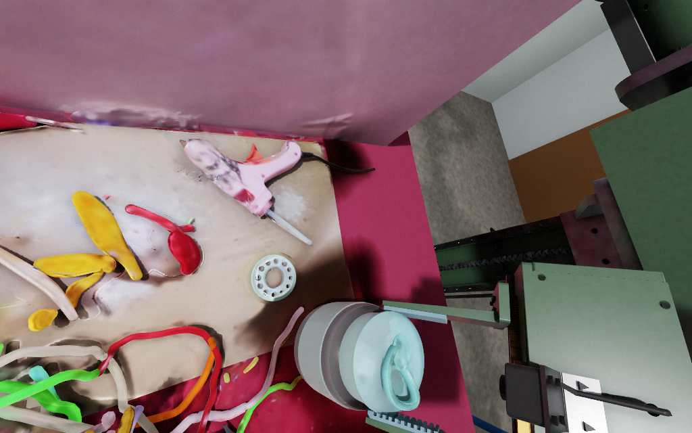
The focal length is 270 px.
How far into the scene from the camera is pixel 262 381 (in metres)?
0.29

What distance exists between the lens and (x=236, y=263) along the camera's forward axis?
0.994 feet

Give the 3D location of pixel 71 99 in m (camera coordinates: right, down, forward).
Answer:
(-0.251, -0.107, 0.249)

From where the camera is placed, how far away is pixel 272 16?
0.710 ft

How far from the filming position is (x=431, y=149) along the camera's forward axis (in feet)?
6.06

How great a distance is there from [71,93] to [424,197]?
160.2cm

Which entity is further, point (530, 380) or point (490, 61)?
point (490, 61)

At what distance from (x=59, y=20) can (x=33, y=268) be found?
0.18m

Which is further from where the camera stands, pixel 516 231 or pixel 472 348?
pixel 472 348

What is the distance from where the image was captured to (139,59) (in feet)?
0.74

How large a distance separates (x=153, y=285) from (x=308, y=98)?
25.6cm

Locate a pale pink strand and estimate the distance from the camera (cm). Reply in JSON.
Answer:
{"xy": [213, 417], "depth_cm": 25.1}

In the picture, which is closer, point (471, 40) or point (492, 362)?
point (471, 40)

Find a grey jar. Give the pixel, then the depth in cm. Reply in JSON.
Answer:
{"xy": [314, 331], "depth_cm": 22.6}

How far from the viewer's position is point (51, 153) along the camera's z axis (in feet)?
0.81

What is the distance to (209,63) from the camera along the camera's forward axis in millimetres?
247

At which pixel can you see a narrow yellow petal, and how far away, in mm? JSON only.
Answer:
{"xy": [88, 265], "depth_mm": 229}

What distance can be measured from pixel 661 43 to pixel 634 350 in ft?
1.18

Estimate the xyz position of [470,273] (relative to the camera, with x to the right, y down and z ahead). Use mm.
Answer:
(340, 156, 742)

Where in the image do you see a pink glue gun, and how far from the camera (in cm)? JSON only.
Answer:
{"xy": [228, 170], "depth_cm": 29.8}

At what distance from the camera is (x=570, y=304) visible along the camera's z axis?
16.4cm
